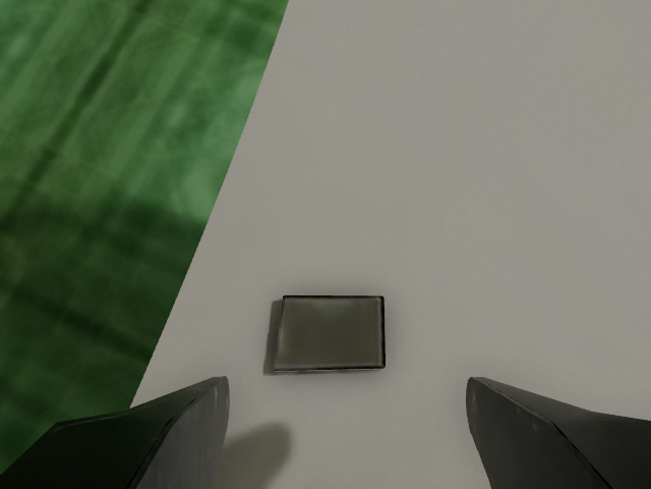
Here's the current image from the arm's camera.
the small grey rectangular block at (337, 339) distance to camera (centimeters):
12.9
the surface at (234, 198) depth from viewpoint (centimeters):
14.2
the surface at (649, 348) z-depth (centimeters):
13.3
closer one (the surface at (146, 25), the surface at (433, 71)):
surface at (433, 71)
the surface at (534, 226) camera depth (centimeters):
14.0
